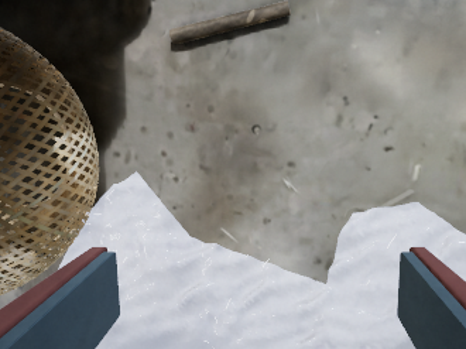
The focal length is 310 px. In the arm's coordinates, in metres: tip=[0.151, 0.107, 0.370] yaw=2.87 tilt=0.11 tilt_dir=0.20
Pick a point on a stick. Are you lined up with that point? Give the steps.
Stick: at (281, 6)
Going straight down, the gripper lands at: (300, 122)
Error right in the picture ≈ -0.030 m
Error up in the picture ≈ 0.174 m
Picture right, in the arm's axes = (cos(yaw), sin(yaw)) = (cos(2.87), sin(2.87)) = (-0.963, 0.268)
Picture up, in the arm's axes = (-sin(yaw), cos(yaw)) = (-0.268, -0.963)
Move = error right · picture right + error up · picture up = -0.030 · (-0.963, 0.268) + 0.174 · (-0.268, -0.963) = (-0.018, -0.176) m
Target = tip + move = (0.151, 0.107) + (-0.018, -0.176) = (0.133, -0.069) m
Distance to move = √((-0.018)² + (-0.176)²) = 0.177 m
Lined up (within 0.02 m)? 0.177 ≥ 0.02, so no
